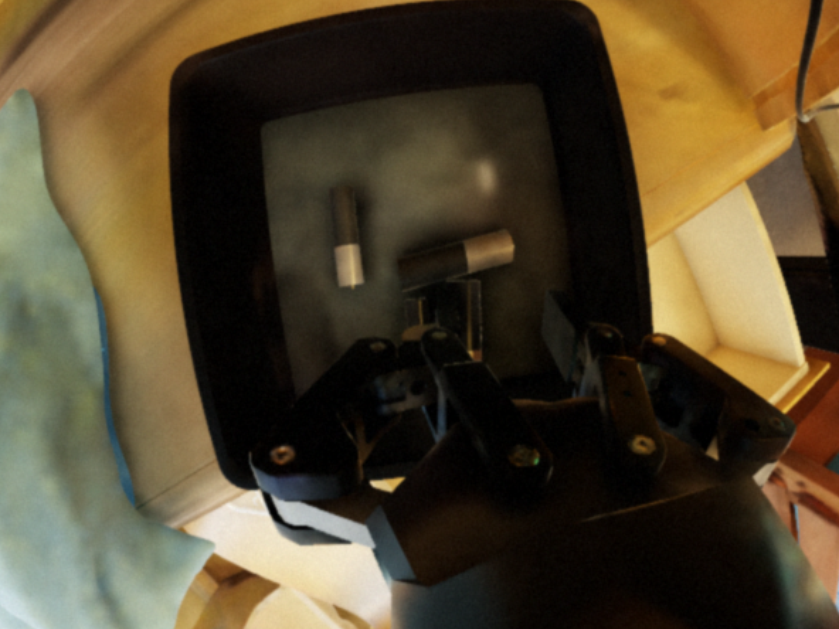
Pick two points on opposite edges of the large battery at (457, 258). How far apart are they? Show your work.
True size: about 4.8 cm
Opposite edges: (398, 275), (512, 244)
Apparent size = sqrt((512 - 398)^2 + (275 - 244)^2) = 118 px
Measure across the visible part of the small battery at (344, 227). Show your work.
True size: about 4.4 cm
Opposite edges: (340, 185), (351, 288)
Apparent size = sqrt((351 - 340)^2 + (288 - 185)^2) = 104 px
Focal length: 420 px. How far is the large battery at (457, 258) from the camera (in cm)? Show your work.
Distance from the camera = focal length * true size / apparent size = 420 * 4.8 / 118 = 17.1 cm
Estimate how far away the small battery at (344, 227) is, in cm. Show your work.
Distance from the camera = focal length * true size / apparent size = 420 * 4.4 / 104 = 17.8 cm
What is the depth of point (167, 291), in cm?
18.2
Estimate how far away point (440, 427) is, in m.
0.11
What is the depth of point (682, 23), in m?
0.17
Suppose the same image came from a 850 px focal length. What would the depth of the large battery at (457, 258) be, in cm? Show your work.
Distance from the camera = focal length * true size / apparent size = 850 * 4.8 / 118 = 34.6 cm
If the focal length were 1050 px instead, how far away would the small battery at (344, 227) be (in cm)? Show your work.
Distance from the camera = focal length * true size / apparent size = 1050 * 4.4 / 104 = 44.4 cm
